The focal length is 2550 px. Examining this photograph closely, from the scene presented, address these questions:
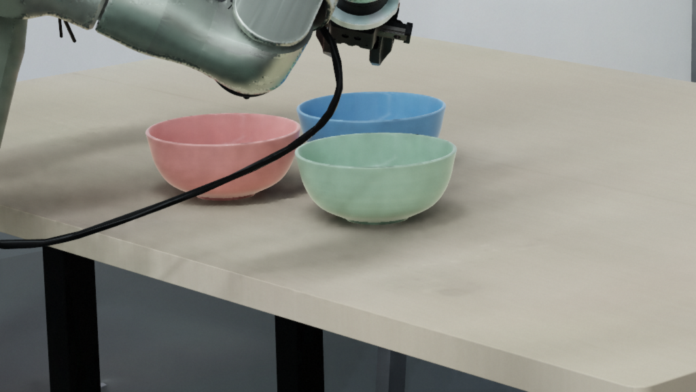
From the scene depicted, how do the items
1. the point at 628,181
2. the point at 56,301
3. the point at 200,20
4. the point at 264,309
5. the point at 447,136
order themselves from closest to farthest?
1. the point at 200,20
2. the point at 264,309
3. the point at 628,181
4. the point at 447,136
5. the point at 56,301

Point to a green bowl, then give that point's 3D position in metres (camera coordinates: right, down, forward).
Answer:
(394,177), at (0.037, -0.014, 2.036)

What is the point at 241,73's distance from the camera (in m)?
1.820

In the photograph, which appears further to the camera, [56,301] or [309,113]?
[56,301]

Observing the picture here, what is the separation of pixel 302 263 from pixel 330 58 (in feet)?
2.869

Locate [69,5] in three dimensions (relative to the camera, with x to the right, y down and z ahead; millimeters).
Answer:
(-196, -134, 1797)

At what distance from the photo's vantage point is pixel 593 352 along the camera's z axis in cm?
172.5

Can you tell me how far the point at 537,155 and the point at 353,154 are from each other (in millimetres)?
236

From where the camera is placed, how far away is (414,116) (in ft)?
7.602

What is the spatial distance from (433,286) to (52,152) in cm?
60.4

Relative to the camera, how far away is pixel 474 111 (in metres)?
2.521

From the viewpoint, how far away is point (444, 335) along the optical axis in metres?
1.780

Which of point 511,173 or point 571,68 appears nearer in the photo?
point 511,173

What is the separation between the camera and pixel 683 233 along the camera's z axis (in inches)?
79.98

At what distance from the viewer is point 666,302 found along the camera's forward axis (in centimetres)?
184.1

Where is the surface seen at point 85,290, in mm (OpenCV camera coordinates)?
(-274, 99, 2664)

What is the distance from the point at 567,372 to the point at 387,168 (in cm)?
38.3

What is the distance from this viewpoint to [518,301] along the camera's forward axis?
1.852 metres
